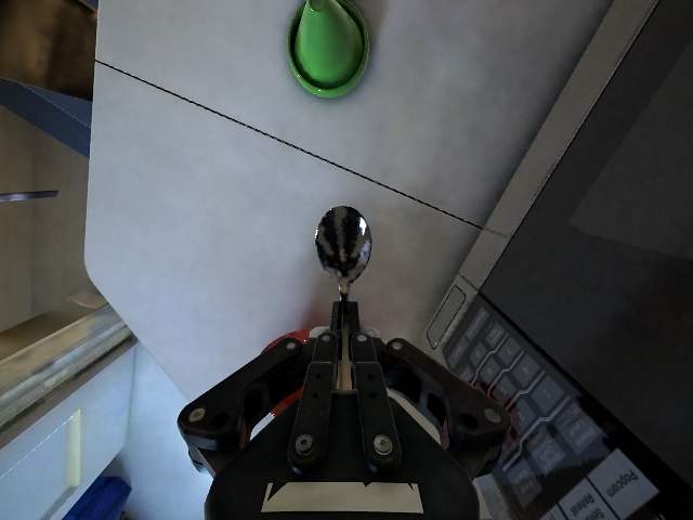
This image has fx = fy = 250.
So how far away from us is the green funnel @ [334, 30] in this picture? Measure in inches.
7
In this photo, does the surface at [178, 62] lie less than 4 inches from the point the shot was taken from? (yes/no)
No
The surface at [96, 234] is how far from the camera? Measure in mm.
280
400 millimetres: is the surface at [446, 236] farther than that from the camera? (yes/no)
No
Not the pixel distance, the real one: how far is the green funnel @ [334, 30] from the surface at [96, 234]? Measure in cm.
32
